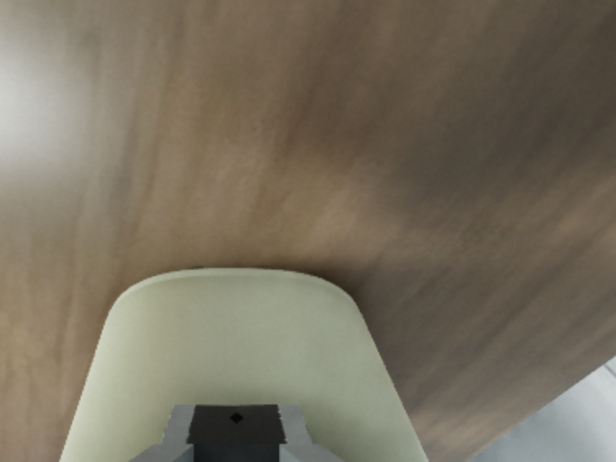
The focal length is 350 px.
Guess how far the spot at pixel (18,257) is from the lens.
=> Seen from the camera, the spot at pixel (18,257) lies at a depth of 13.1 cm.
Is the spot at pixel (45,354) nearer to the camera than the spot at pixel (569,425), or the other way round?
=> Out of the spot at pixel (569,425) and the spot at pixel (45,354), closest to the camera is the spot at pixel (45,354).
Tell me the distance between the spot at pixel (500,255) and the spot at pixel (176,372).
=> The distance from the spot at pixel (500,255) to the spot at pixel (176,372) is 15.0 cm.
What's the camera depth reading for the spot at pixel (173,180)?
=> The range from the camera to the spot at pixel (173,180) is 12.8 cm.
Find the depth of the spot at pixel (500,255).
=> The estimated depth of the spot at pixel (500,255) from the camera is 18.0 cm.
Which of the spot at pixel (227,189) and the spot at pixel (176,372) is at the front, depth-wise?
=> In the comparison between the spot at pixel (227,189) and the spot at pixel (176,372), the closer to the camera is the spot at pixel (176,372).
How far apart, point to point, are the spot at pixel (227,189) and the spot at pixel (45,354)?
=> Between the spot at pixel (227,189) and the spot at pixel (45,354), the distance is 14.2 cm.
